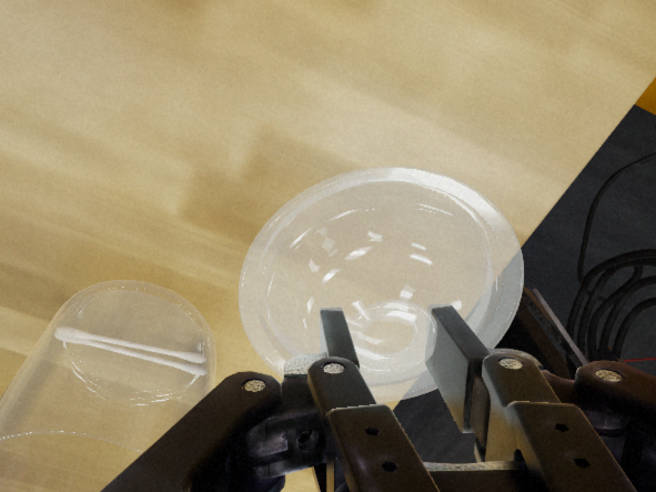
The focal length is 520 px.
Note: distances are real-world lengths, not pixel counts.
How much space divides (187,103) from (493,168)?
12.9cm

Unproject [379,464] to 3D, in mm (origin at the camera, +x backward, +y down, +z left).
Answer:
(-82, 34, -8)

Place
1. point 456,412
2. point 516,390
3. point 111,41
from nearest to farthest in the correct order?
point 516,390
point 456,412
point 111,41

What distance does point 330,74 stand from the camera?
8.08 inches

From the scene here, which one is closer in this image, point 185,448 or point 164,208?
point 185,448

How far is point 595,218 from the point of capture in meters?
1.121

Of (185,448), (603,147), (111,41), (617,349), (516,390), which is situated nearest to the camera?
(185,448)

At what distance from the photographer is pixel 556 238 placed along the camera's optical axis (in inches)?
44.70

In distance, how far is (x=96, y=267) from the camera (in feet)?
0.771

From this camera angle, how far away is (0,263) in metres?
0.229

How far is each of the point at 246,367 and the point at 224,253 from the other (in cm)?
7.0

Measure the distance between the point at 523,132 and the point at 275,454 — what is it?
16.8 centimetres

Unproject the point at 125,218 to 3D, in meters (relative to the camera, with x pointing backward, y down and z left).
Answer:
(-0.225, -0.012, 0.091)

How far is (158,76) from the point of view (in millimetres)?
198

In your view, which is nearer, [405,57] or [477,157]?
[405,57]

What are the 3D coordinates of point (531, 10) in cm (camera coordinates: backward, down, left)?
(-20.3, -8.4, -7.1)

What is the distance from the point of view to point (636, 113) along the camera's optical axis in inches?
40.25

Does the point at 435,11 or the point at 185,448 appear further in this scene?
the point at 435,11

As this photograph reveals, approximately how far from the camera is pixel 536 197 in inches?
9.44

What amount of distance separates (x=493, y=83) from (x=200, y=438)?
17.7 cm

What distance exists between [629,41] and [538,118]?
38 millimetres

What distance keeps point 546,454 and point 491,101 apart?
0.161 m

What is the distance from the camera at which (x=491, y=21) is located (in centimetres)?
20.3
